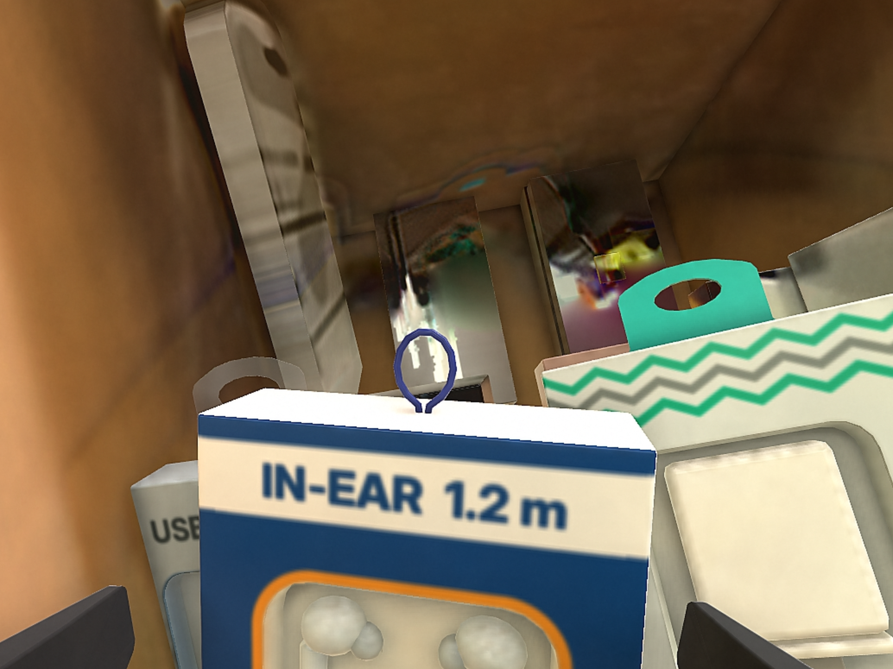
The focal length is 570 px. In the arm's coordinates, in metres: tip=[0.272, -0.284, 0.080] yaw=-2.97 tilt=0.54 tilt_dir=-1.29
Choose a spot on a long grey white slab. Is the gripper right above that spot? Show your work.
Long grey white slab: at (282, 235)
Where the gripper would land: (409, 611)
Error right in the image ~ -0.057 m
Error up in the image ~ 0.110 m
Image right, in the arm's axes = (cos(yaw), sin(yaw)) = (cos(-2.97), sin(-2.97)) = (-0.985, -0.171)
Image up, in the arm's axes = (-sin(yaw), cos(yaw)) = (0.171, -0.985)
Move = error right * image right + error up * image up = -0.057 * (-0.985, -0.171) + 0.110 * (0.171, -0.985) = (0.075, -0.099) m
Goal = tip + move = (0.272, -0.284) + (0.075, -0.099) = (0.347, -0.383) m
Length of the move = sqrt(0.075**2 + (-0.099)**2) = 0.124 m
Lined up (within 0.02 m)? 0.124 >= 0.02, so no
